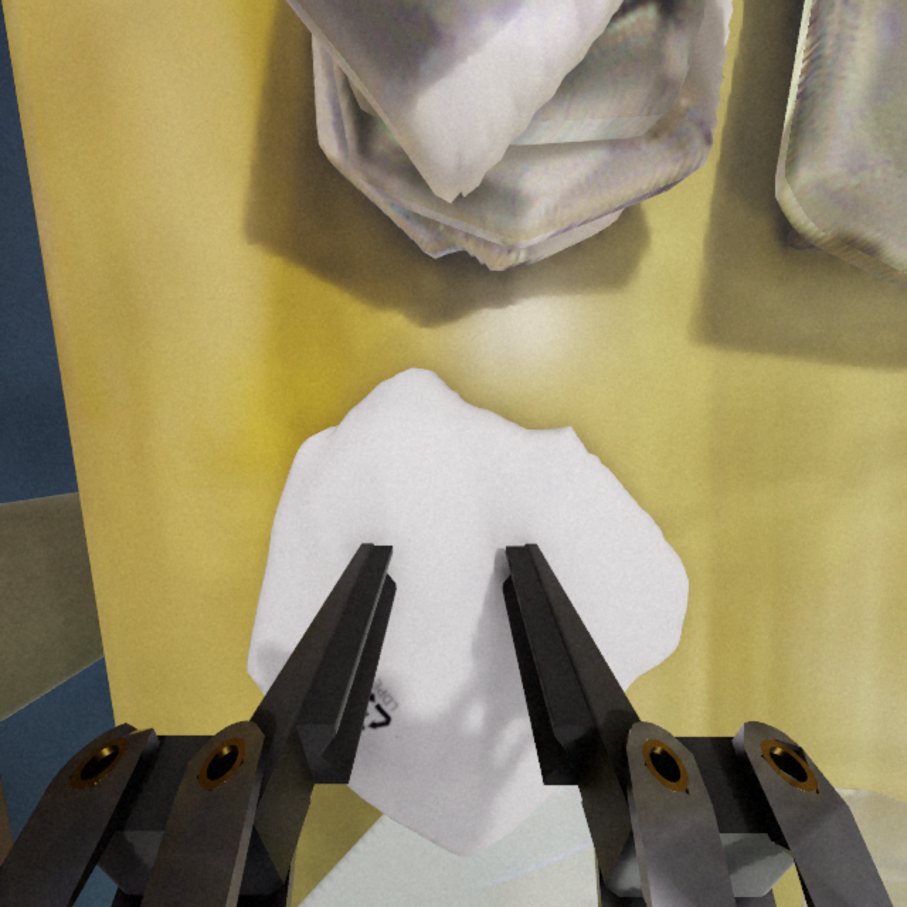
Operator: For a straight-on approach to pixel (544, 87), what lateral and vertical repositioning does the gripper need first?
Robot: 0.024 m right / 0.142 m up
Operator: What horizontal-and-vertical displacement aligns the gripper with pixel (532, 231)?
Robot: 0.031 m right / 0.123 m up
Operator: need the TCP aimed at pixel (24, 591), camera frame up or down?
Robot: Down
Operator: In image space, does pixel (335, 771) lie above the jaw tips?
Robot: No
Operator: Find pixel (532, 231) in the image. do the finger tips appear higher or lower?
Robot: Lower
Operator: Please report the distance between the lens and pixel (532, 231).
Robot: Roughly 0.101 m
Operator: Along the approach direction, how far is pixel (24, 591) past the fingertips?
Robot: Roughly 0.052 m
